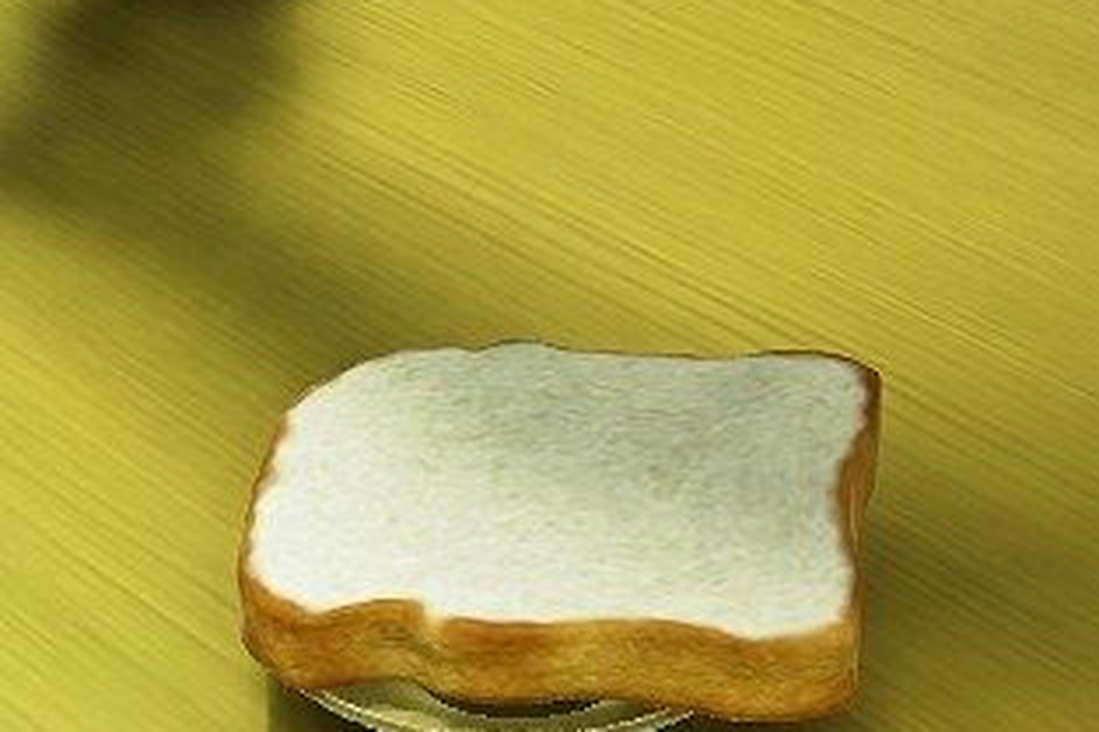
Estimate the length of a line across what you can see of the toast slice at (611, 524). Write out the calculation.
True size ≈ 10.1 cm
Endpoints: (252, 500), (857, 541)
Size in the image = √((857 − 252)² + (541 − 500)²) = 606 px
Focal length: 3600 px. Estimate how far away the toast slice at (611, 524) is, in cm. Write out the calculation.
Depth = focal length × true size / size in the image = 3600 × 10.1 / 606 = 60.0 cm
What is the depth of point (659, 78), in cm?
80.9
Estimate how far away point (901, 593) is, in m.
0.637
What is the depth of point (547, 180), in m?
0.773
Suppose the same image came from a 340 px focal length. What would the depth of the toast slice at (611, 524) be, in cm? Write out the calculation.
Depth = focal length × true size / size in the image = 340 × 10.1 / 606 = 5.7 cm
